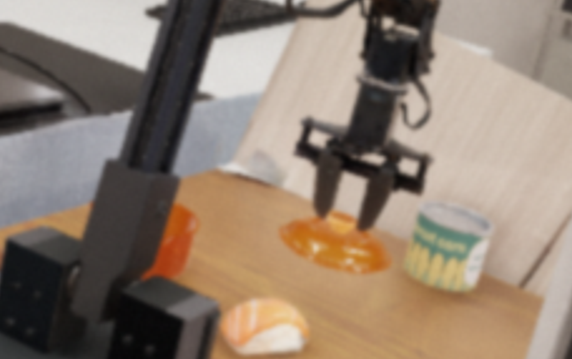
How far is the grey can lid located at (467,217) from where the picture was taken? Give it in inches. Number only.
36.8
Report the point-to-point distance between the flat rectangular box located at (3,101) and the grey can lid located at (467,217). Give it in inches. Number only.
17.8
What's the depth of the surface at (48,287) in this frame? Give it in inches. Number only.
19.2
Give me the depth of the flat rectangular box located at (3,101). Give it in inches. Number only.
39.7
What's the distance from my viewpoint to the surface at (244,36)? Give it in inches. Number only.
65.8
